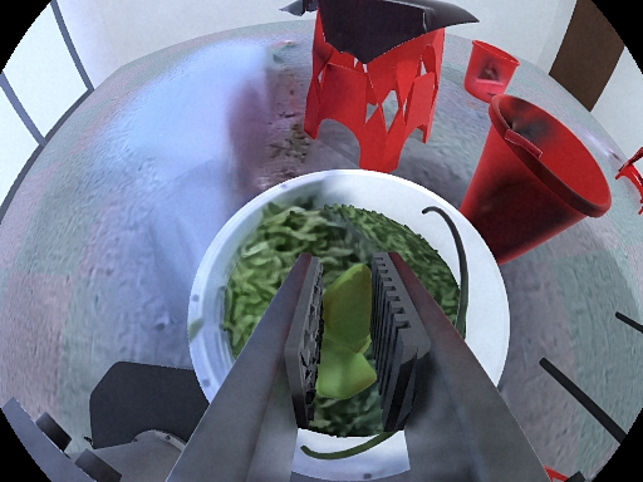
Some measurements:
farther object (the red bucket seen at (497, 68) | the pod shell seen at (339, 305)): the red bucket
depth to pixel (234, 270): 32.5 cm
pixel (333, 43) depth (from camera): 43.4 cm
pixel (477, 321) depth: 28.2 cm
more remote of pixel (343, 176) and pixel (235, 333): pixel (343, 176)
